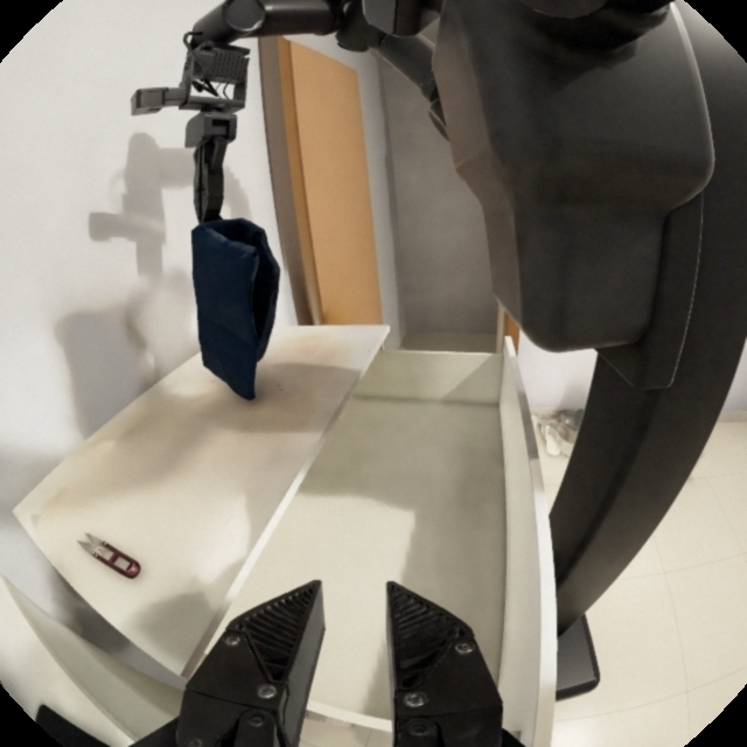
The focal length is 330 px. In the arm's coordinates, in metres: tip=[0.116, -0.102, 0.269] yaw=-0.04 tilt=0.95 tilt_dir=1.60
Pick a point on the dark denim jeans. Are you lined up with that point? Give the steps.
Dark denim jeans: at (243, 248)
Spot straight below the gripper: (392, 692)
Offset right in the picture ≈ -0.144 m
Offset up in the picture ≈ 0.353 m
Picture right, in the arm's axes = (cos(yaw), sin(yaw)) = (cos(-0.04), sin(-0.04)) = (0.999, -0.040)
Picture up, in the arm's axes = (-sin(yaw), cos(yaw)) = (0.040, 0.999)
Move = offset right × picture right + offset up × picture up = -0.144 × (0.999, -0.040) + 0.353 × (0.040, 0.999) = (-0.130, 0.358) m
New position = tip + move = (0.116, -0.102) + (-0.130, 0.358) = (-0.014, 0.256) m
Length of the move = √((-0.130)² + 0.358²) = 0.381 m
Lined up (within 0.02 m)? 0.381 ≥ 0.02, so no
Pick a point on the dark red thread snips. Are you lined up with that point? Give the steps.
Dark red thread snips: at (133, 572)
Spot straight below the gripper: (392, 692)
Offset right in the picture ≈ -0.236 m
Offset up in the picture ≈ 0.053 m
Picture right, in the arm's axes = (cos(yaw), sin(yaw)) = (cos(-0.04), sin(-0.04)) = (0.999, -0.040)
Picture up, in the arm's axes = (-sin(yaw), cos(yaw)) = (0.040, 0.999)
Move = offset right × picture right + offset up × picture up = -0.236 × (0.999, -0.040) + 0.053 × (0.040, 0.999) = (-0.234, 0.062) m
New position = tip + move = (0.116, -0.102) + (-0.234, 0.062) = (-0.118, -0.040) m
Length of the move = √((-0.234)² + 0.062²) = 0.242 m
Lined up (within 0.02 m)? 0.242 ≥ 0.02, so no
